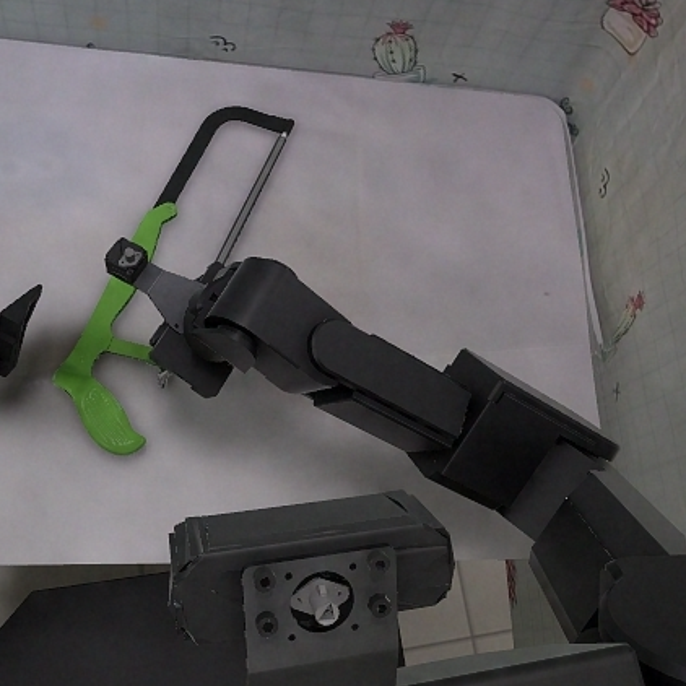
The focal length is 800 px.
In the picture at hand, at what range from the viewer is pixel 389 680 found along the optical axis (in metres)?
0.275

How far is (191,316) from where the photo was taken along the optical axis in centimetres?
64.8

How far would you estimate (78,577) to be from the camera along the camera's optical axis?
1438 mm

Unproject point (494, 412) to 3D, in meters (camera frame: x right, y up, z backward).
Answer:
(0.121, -0.055, -0.642)

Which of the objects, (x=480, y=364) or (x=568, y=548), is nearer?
(x=568, y=548)

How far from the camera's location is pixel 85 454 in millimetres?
794

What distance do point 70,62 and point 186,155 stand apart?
0.183 m

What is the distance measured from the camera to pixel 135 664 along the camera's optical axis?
1.182 metres

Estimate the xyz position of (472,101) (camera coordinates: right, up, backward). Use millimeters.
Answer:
(169, 316, -1049)

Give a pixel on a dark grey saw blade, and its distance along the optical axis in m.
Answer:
(273,153), 0.951 m

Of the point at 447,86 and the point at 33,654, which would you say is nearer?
the point at 447,86

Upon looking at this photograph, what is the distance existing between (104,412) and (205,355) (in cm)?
19.4

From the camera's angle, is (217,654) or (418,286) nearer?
(418,286)

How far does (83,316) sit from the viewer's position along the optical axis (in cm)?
84.4

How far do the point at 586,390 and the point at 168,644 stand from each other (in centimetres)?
72.0

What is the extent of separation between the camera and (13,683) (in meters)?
1.143

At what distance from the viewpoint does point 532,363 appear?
3.049 feet

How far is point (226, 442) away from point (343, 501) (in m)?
0.549
